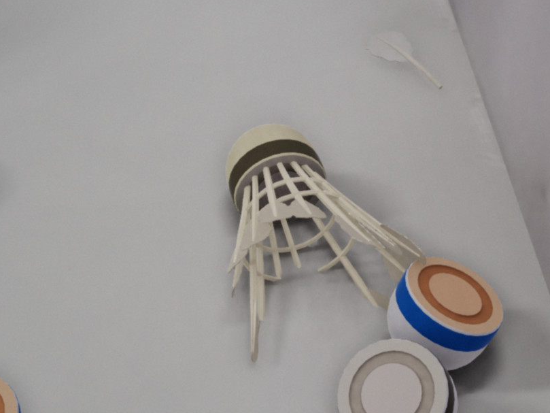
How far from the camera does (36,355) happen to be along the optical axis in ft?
1.03

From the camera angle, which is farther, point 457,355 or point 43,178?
point 43,178

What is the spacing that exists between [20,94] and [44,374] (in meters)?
0.11

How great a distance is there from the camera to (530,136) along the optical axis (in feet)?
1.11

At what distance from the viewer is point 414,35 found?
0.41m

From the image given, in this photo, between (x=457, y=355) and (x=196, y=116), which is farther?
(x=196, y=116)

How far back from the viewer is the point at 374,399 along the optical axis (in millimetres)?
281

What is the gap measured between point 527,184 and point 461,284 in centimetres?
5.3

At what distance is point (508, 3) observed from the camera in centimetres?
35.4

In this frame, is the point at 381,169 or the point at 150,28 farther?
the point at 150,28

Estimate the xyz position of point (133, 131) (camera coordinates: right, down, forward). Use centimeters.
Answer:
(-4.3, -2.3, 37.5)

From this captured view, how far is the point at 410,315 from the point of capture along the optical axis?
0.966 ft

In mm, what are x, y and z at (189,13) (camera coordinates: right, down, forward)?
(-29, -66, 417)

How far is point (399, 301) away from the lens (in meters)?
0.30

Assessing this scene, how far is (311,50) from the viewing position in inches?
15.90

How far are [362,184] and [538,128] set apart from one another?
0.182 feet

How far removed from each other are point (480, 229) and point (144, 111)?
0.11 m
